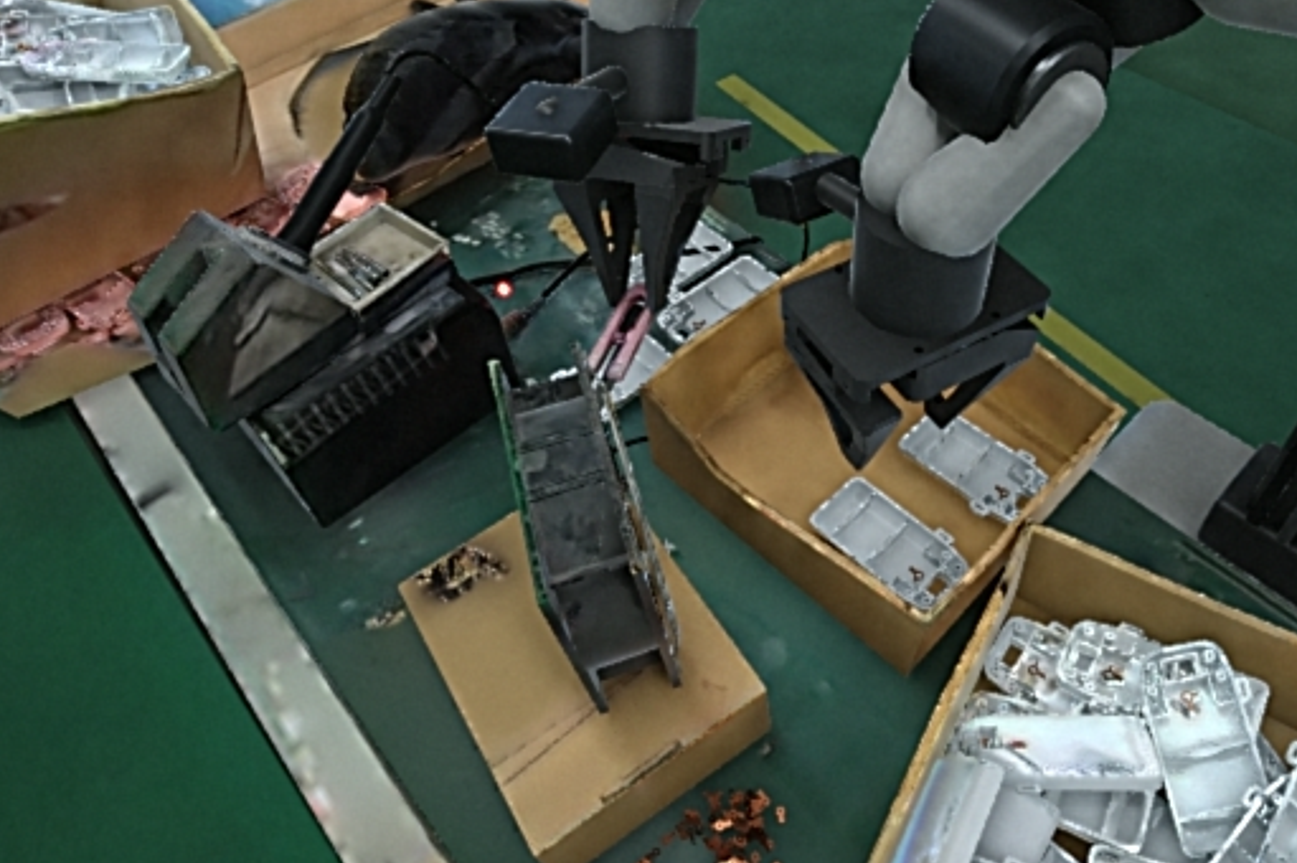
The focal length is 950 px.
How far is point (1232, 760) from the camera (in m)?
0.44
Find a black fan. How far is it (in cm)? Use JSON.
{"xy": [549, 453], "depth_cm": 38.0}
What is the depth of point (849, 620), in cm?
50.5
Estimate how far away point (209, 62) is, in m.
0.63
